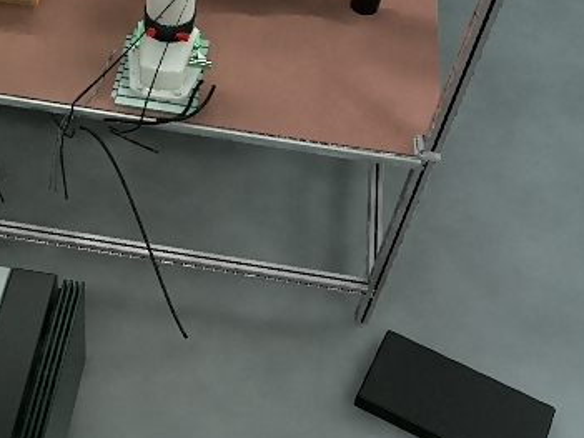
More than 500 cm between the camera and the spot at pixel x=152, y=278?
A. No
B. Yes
A.
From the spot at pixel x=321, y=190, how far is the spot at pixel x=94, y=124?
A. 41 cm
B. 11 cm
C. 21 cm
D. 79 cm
D.
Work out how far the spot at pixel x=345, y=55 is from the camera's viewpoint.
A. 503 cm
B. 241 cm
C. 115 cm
B.
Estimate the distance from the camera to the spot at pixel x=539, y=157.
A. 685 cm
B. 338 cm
B.
